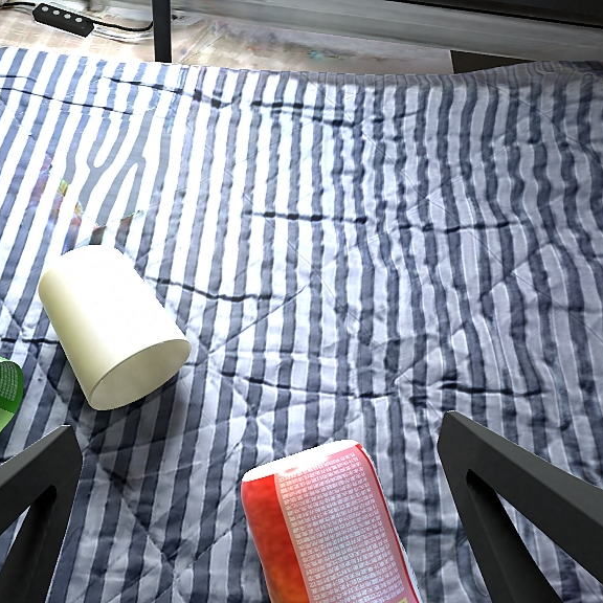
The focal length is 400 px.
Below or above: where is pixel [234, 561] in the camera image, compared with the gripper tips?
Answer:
Below.
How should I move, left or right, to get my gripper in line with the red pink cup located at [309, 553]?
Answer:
Right.
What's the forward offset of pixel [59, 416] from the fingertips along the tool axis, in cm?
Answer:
13.7 cm.
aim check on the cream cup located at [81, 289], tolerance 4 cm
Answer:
No.
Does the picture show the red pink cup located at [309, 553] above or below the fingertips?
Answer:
Below.
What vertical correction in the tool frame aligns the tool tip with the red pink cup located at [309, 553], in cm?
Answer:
11.5 cm down.
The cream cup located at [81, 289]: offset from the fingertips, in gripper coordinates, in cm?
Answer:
10.8 cm to the left, 2.7 cm down, 14.9 cm forward.
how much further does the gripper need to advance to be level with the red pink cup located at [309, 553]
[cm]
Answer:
3.5 cm.
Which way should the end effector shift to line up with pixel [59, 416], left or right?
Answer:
Left.
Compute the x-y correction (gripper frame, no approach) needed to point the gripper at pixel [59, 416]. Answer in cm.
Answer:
13.8 cm to the left, 12.2 cm down.
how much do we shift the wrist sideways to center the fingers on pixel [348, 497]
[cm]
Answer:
4.8 cm to the right.
